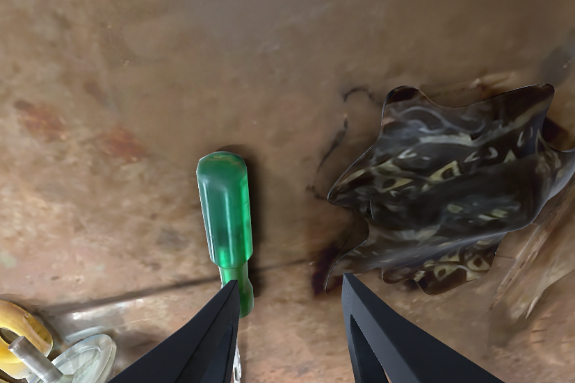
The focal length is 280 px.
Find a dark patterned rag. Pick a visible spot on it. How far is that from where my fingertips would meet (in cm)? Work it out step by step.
Where the fingertips would meet: pixel (290, 289), depth ≈ 11.2 cm
Dark patterned rag: pixel (416, 209), depth ≈ 12.9 cm
Ahead = object depth − fingertip depth = 12.9 − 11.2 = 1.7 cm
Right of the fingertips ≈ 5.7 cm
Down from the fingertips ≈ -3.0 cm
Distance = √(ahead² + right² + down²) = √(1.7² + 5.7² + (-3.0)²) = 6.7 cm
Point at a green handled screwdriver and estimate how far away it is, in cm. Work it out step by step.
Position in the image: (234, 213)
Opposite edges: (207, 238), (251, 231)
Apparent size = √((251 − 207)² + (238 − 231)²) = 45 px
Real size ≈ 2.2 cm
Depth = focal length × real size ÷ apparent size = 280 × 2.2 ÷ 45 = 13.7 cm
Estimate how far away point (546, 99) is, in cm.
10.7
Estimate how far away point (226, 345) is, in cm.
9.5
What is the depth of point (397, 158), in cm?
11.2
